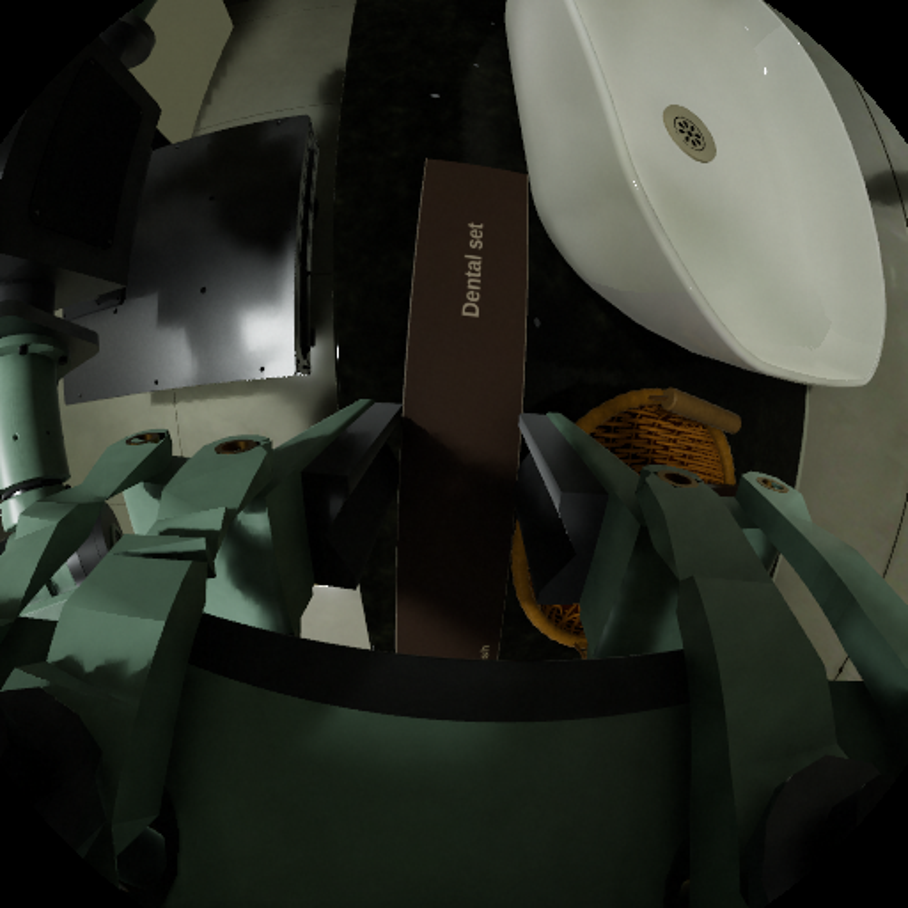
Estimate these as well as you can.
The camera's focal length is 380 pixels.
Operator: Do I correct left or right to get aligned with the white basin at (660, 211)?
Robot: right
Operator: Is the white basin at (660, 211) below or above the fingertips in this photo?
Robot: above
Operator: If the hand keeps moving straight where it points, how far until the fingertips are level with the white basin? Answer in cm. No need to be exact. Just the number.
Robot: 16
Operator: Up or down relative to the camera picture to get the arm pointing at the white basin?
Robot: up
